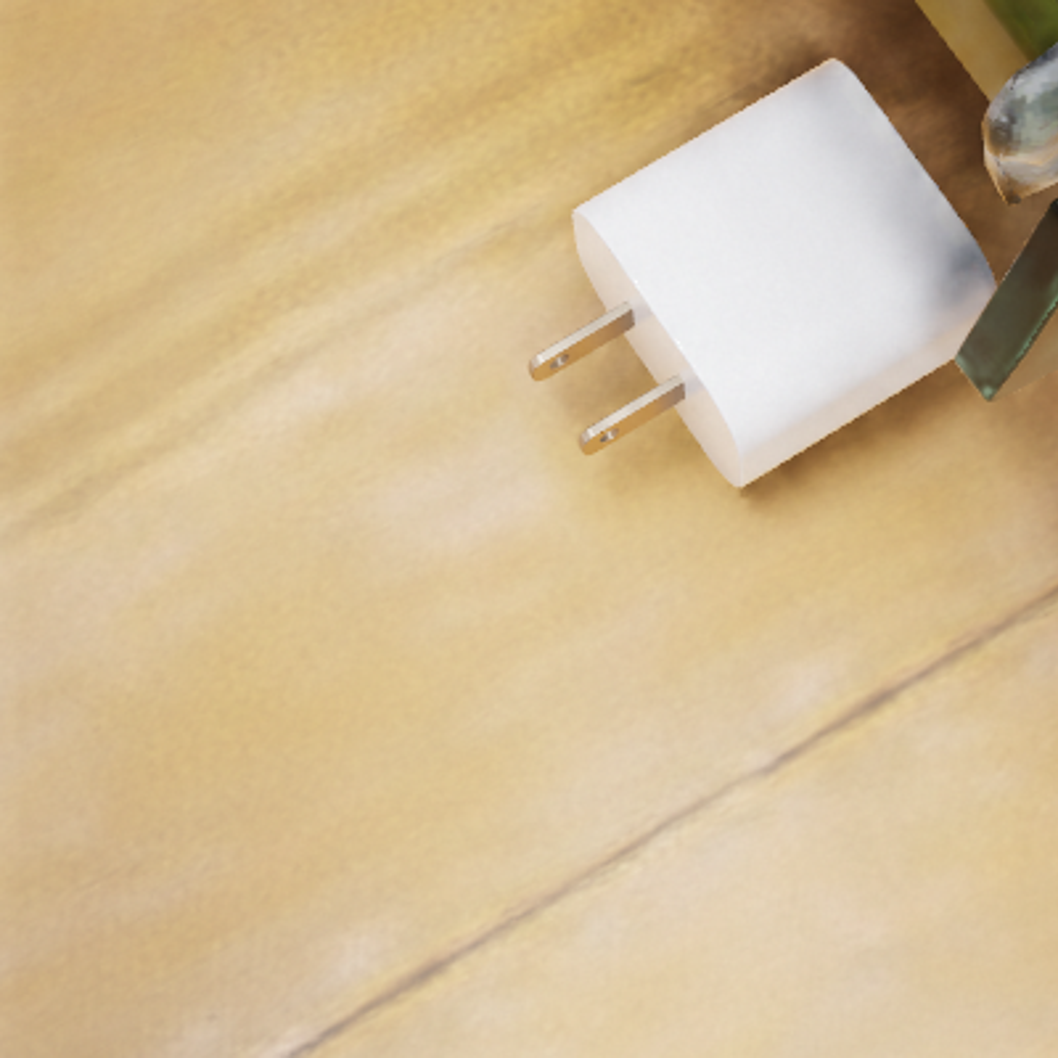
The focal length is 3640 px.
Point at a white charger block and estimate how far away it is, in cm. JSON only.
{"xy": [802, 334], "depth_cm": 47.8}
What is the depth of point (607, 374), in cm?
50.6
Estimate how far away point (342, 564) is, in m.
0.496
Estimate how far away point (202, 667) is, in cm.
49.1
